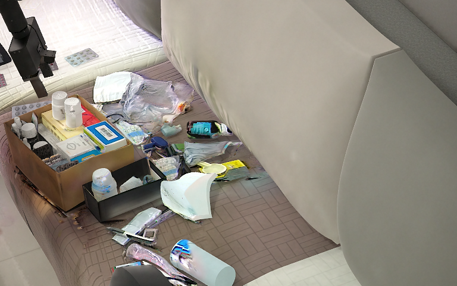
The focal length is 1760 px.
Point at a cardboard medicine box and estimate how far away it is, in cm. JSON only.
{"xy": [67, 189], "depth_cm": 393.9}
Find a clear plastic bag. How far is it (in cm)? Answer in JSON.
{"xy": [153, 96], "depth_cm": 423.7}
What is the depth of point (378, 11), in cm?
383.2
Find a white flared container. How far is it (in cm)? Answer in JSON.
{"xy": [178, 199], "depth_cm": 391.8}
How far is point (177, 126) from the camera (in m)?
4.18
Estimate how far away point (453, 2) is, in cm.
372.5
